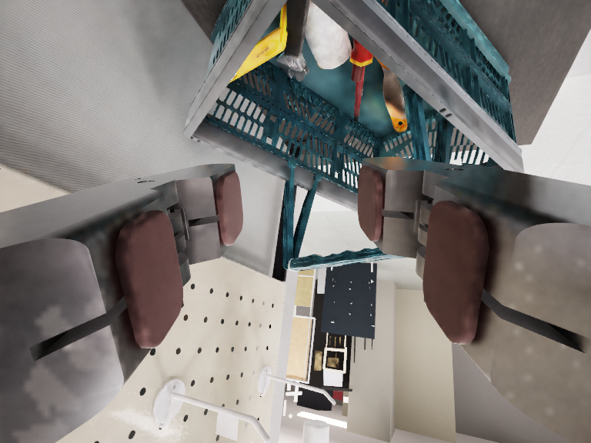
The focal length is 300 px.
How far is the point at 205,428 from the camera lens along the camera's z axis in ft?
0.978

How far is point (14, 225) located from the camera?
0.053 meters

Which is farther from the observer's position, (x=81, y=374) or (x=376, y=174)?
(x=376, y=174)

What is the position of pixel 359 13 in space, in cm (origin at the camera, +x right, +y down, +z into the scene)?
(3.8, -12.4, 17.7)

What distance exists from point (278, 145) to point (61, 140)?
1.168 ft

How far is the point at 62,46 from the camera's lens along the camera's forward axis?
0.221 meters

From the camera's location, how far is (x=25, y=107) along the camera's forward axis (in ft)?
0.655

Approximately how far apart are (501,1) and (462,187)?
34.5 centimetres

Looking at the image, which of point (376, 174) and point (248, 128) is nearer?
point (376, 174)

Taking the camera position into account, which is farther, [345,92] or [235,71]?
[345,92]

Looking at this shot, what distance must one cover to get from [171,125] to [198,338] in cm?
22.1

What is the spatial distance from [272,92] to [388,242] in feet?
1.032

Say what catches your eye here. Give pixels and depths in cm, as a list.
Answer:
- basket (445, 60): 25.6 cm
- adjustable wrench (294, 63): 34.8 cm

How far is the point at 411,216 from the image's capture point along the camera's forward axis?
4.31 inches

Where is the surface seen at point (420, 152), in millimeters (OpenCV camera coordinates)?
(91, -50, 217)

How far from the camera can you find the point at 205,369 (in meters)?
0.301

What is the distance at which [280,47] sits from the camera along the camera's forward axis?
31.4 centimetres

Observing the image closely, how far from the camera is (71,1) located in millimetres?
227
